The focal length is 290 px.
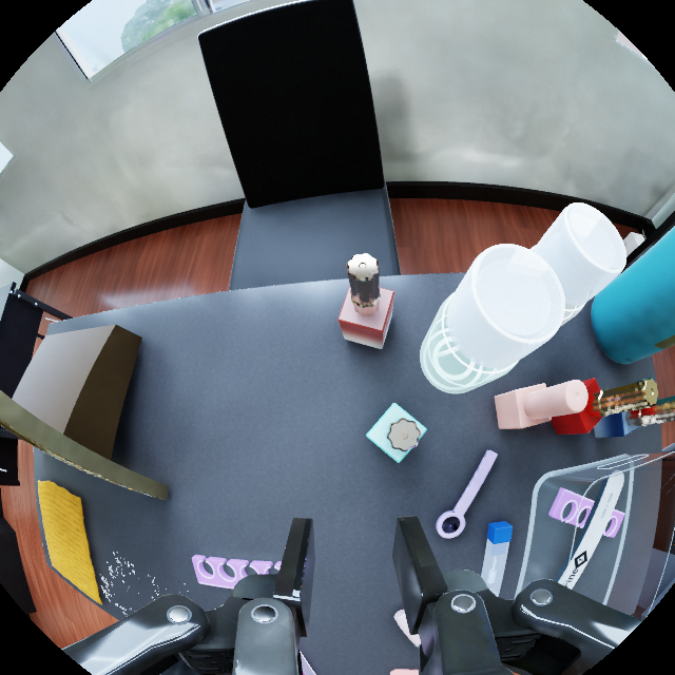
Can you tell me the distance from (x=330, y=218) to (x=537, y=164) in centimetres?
101.7

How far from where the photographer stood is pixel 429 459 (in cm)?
18.5

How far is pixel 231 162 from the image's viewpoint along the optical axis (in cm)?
99.4

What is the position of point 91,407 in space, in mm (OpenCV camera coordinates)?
(-207, 59, 174)

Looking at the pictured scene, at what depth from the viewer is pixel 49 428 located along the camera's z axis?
0.099 meters

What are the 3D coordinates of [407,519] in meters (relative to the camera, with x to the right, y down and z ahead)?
(0.023, 0.060, 0.080)

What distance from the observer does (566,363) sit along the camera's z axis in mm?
188

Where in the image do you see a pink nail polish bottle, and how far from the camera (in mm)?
(512, 401), 161 mm

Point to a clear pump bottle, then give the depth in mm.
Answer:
(508, 325), 91 mm

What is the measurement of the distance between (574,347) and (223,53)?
73.5 cm

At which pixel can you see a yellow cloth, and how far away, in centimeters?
(56, 502), 19.8 centimeters

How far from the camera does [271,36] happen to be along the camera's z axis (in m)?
0.321

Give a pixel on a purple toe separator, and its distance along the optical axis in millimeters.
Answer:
[224,581], 163 millimeters

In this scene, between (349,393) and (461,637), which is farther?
(349,393)

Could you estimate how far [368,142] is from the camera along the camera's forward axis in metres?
0.523

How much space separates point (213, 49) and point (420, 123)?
76.0 centimetres

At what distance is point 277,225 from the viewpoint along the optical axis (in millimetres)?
635

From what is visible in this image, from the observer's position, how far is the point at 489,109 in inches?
27.14

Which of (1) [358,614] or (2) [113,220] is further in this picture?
(2) [113,220]

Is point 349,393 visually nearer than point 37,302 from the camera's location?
Yes

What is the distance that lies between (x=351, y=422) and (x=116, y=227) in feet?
6.085
